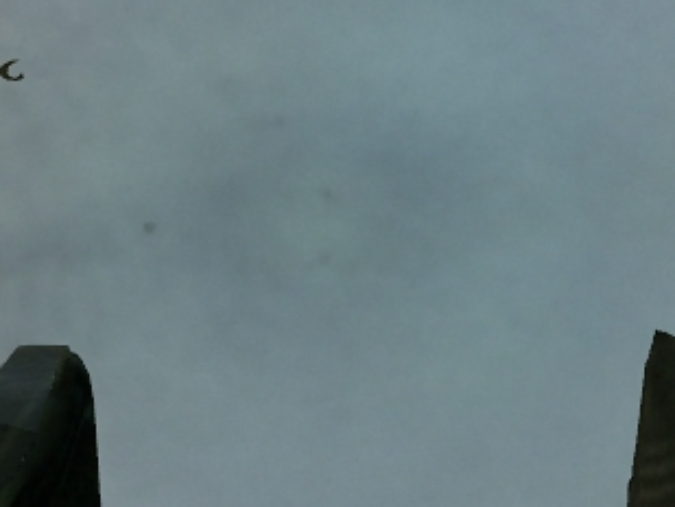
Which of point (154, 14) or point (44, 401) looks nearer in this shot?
point (44, 401)

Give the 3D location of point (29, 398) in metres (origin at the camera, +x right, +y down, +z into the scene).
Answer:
(-0.022, 0.010, 0.105)

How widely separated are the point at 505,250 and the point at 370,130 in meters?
0.054

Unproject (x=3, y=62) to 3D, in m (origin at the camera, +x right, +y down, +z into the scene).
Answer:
(-0.096, -0.055, 0.420)

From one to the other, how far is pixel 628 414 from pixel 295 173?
11.0 centimetres

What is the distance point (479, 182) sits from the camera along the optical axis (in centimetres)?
40.1

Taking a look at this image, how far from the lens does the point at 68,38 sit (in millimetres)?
428

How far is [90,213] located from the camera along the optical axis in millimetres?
386

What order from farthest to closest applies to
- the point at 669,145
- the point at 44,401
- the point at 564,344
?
the point at 669,145, the point at 564,344, the point at 44,401

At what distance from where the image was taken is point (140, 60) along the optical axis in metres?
0.423

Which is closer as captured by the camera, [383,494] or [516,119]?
[383,494]

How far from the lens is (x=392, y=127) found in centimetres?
41.2

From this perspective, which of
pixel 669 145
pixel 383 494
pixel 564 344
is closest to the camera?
pixel 383 494

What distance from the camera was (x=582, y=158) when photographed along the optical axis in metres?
0.408

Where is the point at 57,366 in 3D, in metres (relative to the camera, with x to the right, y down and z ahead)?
(-0.021, 0.009, 0.113)

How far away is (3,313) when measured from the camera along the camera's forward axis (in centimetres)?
36.4

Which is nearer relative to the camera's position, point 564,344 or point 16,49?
point 564,344

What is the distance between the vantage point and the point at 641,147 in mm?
412

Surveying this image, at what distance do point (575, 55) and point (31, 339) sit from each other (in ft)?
0.596

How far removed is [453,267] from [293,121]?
66mm

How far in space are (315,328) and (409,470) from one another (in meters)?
0.045

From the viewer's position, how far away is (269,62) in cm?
42.6

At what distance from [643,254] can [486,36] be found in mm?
90
